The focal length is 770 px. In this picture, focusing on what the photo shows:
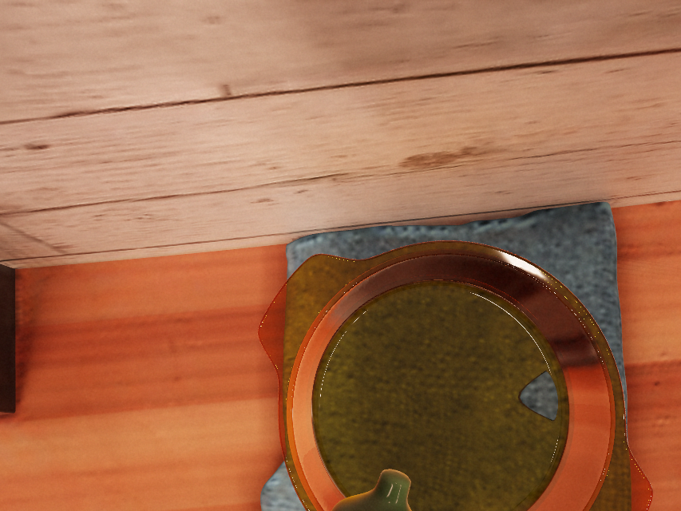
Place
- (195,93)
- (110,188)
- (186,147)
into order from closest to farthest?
(195,93)
(186,147)
(110,188)

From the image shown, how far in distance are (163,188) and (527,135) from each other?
79 millimetres

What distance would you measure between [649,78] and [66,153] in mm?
106

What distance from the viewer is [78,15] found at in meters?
0.095

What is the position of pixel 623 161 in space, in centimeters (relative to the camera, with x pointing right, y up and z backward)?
(7.0, 2.3, -18.7)

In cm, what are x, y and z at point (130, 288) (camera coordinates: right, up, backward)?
(-6.6, -1.0, -24.3)

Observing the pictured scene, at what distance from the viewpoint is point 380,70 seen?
12.0 cm

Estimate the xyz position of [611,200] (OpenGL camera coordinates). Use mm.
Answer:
(82, 17, -230)

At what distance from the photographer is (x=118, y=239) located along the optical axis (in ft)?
0.707

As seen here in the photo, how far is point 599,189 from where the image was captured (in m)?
0.214

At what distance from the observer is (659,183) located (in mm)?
214

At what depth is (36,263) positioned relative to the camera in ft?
0.784

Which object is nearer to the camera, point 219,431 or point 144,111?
point 144,111

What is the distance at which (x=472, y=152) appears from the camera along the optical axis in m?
0.167

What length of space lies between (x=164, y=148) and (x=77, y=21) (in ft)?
0.164

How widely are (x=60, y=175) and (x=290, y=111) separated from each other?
0.053 metres

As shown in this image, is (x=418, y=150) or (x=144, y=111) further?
(x=418, y=150)

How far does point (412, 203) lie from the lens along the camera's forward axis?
0.207 meters

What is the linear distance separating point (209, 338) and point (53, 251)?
0.052 m

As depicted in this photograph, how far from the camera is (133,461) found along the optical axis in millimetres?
234

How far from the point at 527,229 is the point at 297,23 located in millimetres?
143

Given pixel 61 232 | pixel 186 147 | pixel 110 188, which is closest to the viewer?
pixel 186 147

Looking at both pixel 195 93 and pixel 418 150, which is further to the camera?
pixel 418 150
